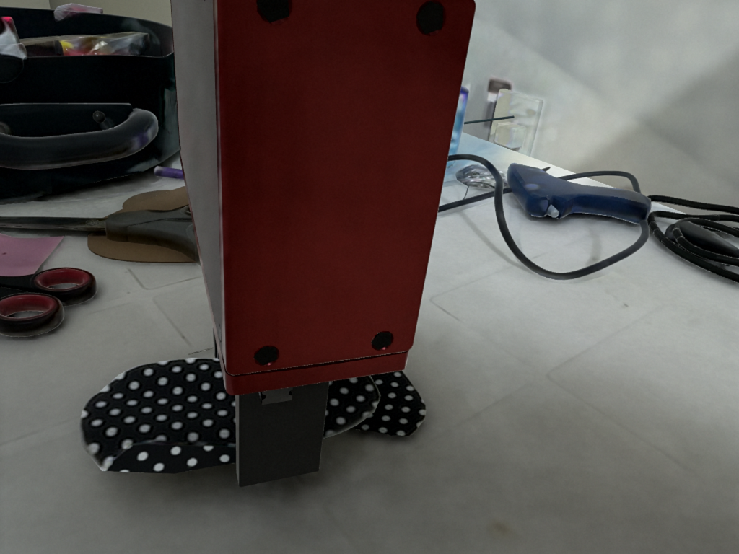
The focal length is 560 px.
more remote of the brown cardboard template at pixel 137,252 and the blue glue gun at pixel 549,199 - The blue glue gun
depth of the large grey scissors at pixel 182,236 - 37.4 cm
farther object (the surface at 372,224 | the surface at 105,44) - The surface at 105,44
depth reading for the surface at 529,500 - 22.7 cm
the surface at 299,160 z distance from camera - 10.0 cm
